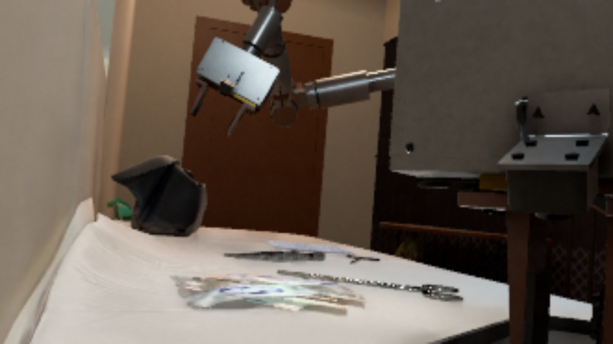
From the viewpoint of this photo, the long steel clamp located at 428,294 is 431 millimetres away.
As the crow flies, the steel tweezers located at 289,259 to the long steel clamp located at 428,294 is 214 millimetres.
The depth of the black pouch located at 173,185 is 830 millimetres.
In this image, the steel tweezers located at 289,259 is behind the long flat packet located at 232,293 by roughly 288 millimetres.
